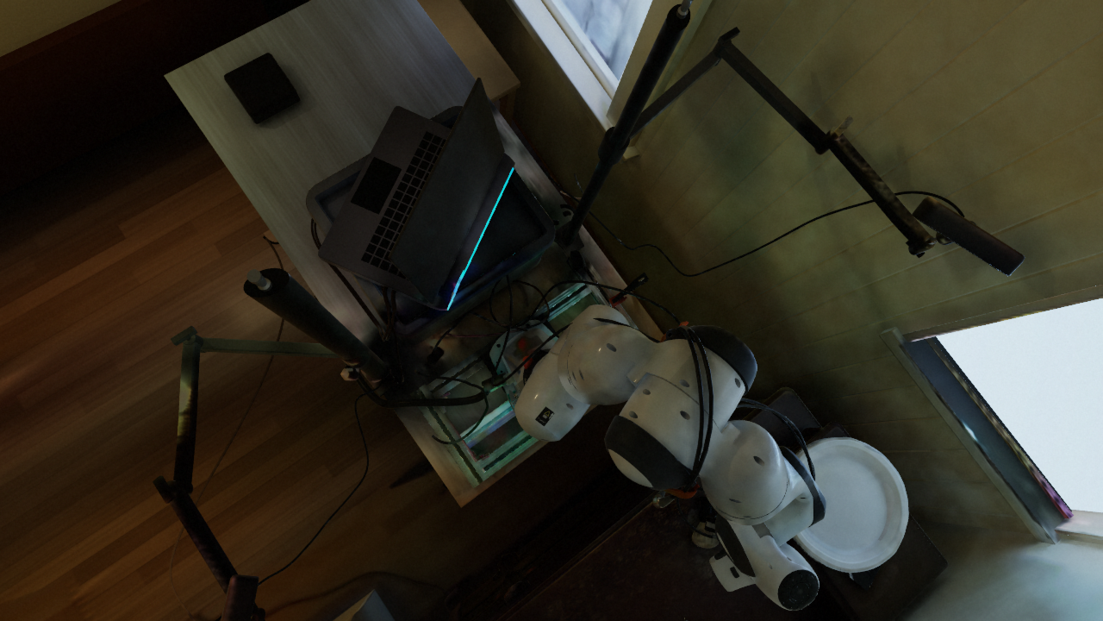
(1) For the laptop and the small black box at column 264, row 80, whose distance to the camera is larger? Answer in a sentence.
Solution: Comparing the small black box at column 264, row 80 and the laptop, the more distant object is the small black box.
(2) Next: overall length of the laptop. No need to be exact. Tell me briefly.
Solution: At its longest, the laptop measures roughly 0.4 meters.
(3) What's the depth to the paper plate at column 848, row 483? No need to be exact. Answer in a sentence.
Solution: The depth at the paper plate at column 848, row 483 is 1.3 meters.
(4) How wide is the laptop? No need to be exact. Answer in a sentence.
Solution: To fit around the laptop, the fingers should spread 0.3 meters.
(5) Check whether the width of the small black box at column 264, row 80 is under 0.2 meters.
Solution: yes
